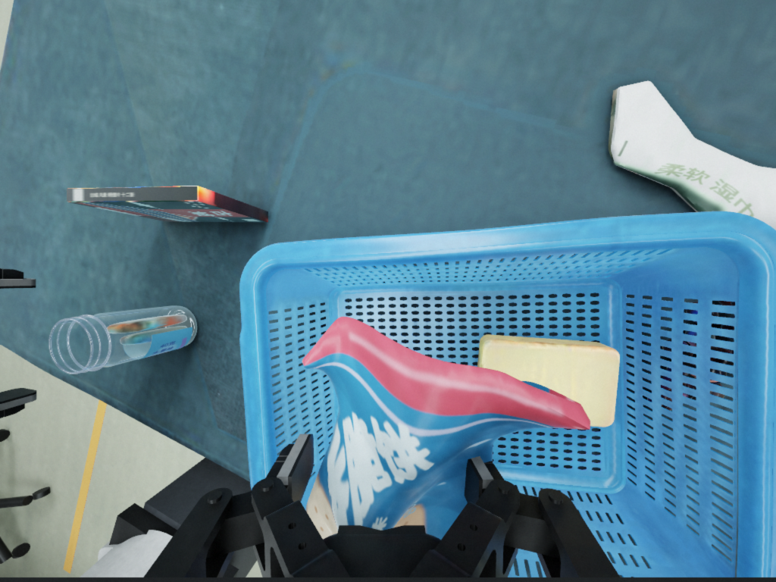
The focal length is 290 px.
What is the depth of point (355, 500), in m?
0.12
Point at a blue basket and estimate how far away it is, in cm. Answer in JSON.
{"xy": [693, 240], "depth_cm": 16.7}
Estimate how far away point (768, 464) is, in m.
0.16
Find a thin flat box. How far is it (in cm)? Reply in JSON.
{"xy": [148, 207], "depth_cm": 27.3}
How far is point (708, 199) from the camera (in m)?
0.24
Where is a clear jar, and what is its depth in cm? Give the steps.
Pixel: (124, 336)
Edge pixels: (118, 311), (127, 362)
Span in pixels = √((127 - 118)² + (362 - 311)²) = 52 px
True span ≈ 5.0 cm
Depth = focal length · true span / span in pixels = 290 · 5.0 / 52 = 27.9 cm
